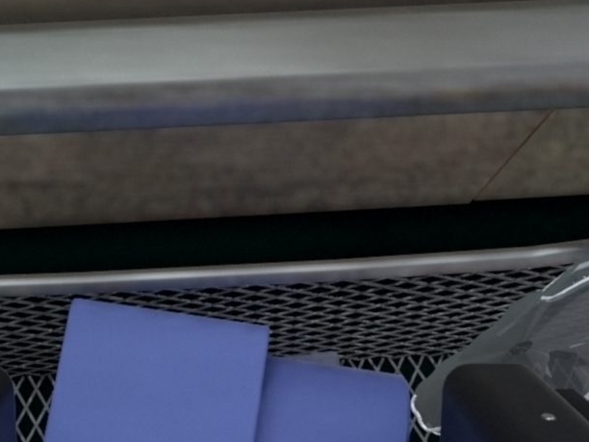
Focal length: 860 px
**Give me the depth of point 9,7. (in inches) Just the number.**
3.2

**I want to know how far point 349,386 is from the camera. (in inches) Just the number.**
3.5

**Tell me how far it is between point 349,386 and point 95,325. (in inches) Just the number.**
1.1

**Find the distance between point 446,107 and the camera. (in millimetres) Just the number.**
82

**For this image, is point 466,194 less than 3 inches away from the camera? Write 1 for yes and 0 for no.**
0

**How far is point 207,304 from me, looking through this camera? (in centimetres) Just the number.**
12.0

